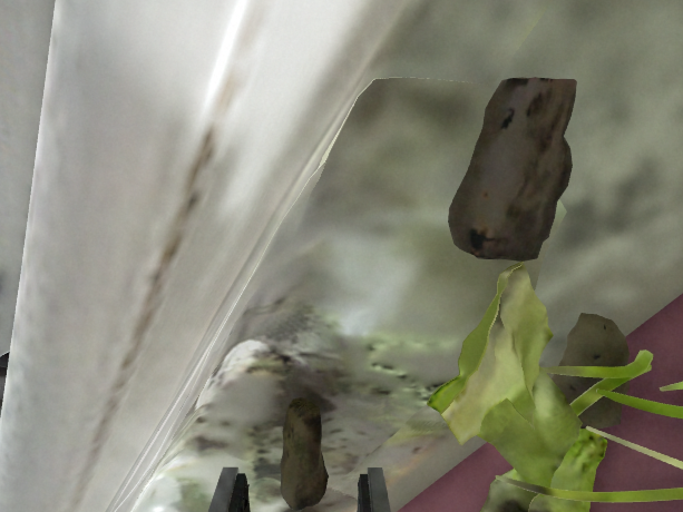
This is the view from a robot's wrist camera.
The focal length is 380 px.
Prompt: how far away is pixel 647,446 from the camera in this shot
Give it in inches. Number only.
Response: 4.7

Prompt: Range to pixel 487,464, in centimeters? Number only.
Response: 16.8

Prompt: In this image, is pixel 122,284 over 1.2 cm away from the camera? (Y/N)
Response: Y.

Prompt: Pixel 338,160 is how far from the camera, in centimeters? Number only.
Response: 8.7

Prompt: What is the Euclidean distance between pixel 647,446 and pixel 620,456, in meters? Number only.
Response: 0.009

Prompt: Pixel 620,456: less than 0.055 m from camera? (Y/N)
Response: N.

